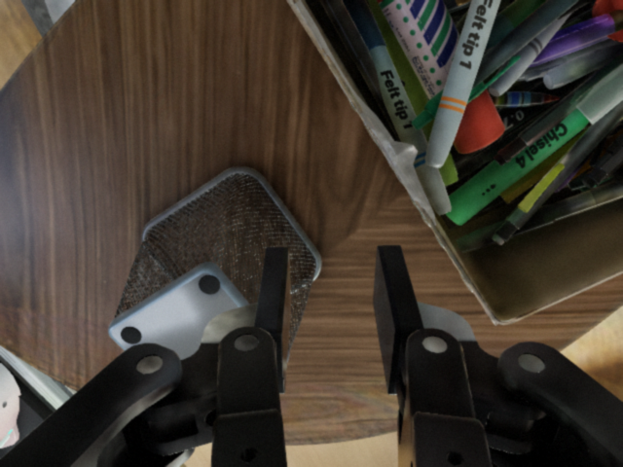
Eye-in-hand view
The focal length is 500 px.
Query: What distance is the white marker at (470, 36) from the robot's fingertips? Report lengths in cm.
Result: Right now, the white marker at (470, 36) is 13 centimetres from the gripper tips.
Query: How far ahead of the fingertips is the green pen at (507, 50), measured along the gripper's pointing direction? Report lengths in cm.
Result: Ignoring sideways offset, the green pen at (507, 50) is ahead of the fingertips along the gripper's pointing direction by 11 centimetres.
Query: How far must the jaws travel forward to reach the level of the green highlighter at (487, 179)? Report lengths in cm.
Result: The axial distance from the jaws to the green highlighter at (487, 179) is 13 centimetres.
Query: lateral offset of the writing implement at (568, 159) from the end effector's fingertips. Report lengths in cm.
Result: The side-to-side move that centers the gripper on the writing implement at (568, 159) is 12 centimetres to the right.
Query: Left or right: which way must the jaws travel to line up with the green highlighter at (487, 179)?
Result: Relative to my fingers, the green highlighter at (487, 179) is on my right.
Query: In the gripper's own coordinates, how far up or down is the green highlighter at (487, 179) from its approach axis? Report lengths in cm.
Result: The TCP, moving up or down in the gripper's frame to center on the green highlighter at (487, 179), needs to go 3 centimetres down.
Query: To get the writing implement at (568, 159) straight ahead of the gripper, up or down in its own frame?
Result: In the end effector's frame, pointing straight at the writing implement at (568, 159) requires the gripper to move down.
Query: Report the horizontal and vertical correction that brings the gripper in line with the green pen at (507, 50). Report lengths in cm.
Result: To face the green pen at (507, 50) head-on, the hand should translate 8 centimetres to the right and 4 centimetres up.
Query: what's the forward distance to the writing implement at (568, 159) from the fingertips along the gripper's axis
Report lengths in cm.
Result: The remaining forward travel before the fingers are even with the writing implement at (568, 159) is 11 centimetres.
